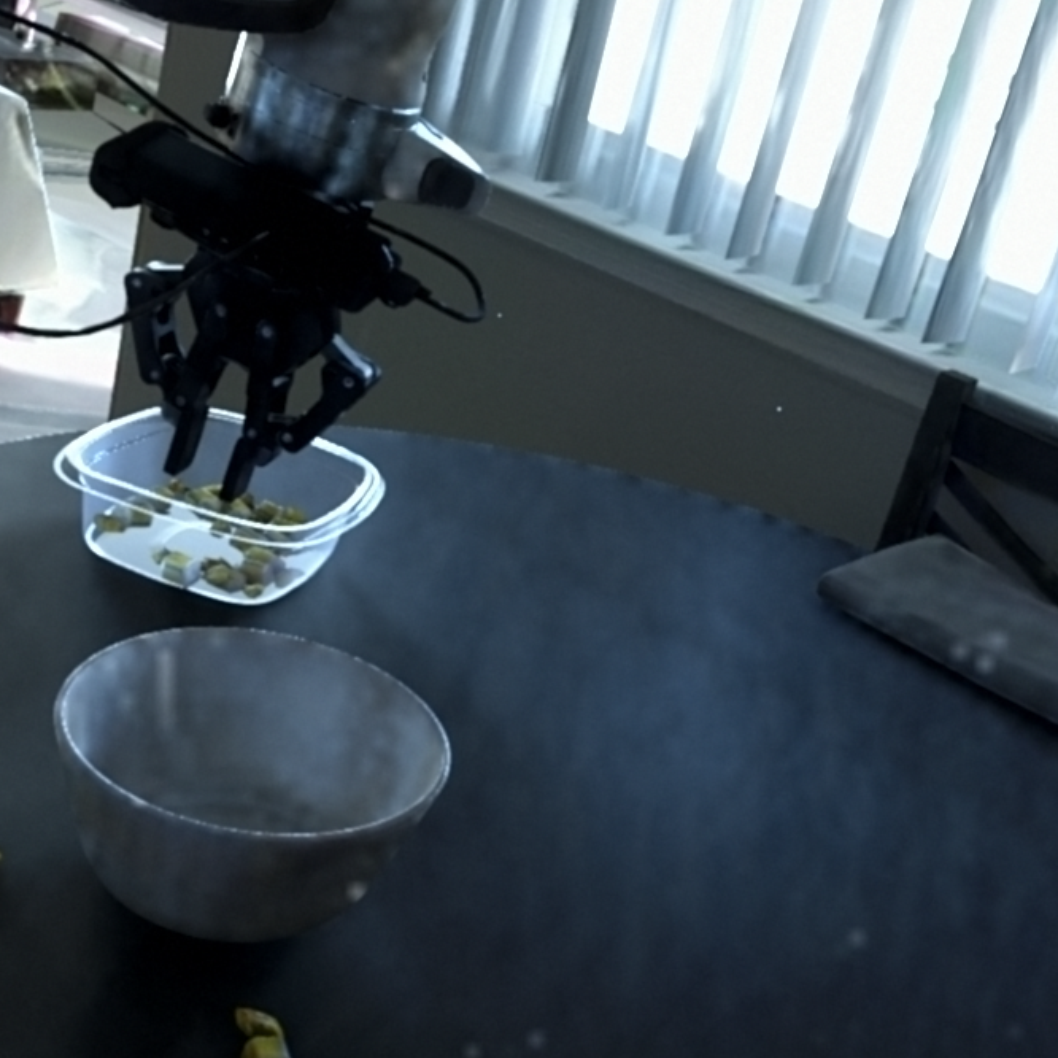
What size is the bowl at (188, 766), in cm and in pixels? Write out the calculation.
Real span ~ 14.8 cm
Edge pixels: (67, 784), (442, 784)
Span in pixels = 442 - 67 = 375 px
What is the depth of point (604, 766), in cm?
85.6
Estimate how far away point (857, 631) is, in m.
1.136
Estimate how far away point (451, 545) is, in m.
1.069
